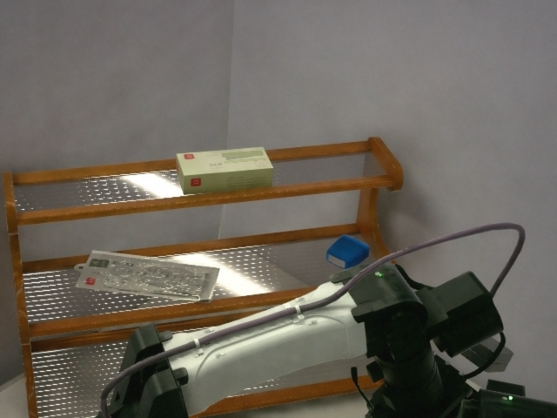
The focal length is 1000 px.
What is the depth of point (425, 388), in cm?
101.0
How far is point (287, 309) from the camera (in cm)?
91.6
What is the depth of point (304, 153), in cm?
132.0
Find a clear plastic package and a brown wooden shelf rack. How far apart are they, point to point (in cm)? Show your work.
Clear plastic package: at (135, 268), depth: about 130.5 cm
Brown wooden shelf rack: at (60, 305), depth: about 124.6 cm
Difference in the image plane: about 9.5 cm
Depth difference = 130.5 - 124.6 = 5.9 cm
Total distance = sqrt(difference in the image plane^2 + depth difference^2) = sqrt(9.5^2 + 5.9^2) = 11.2 cm
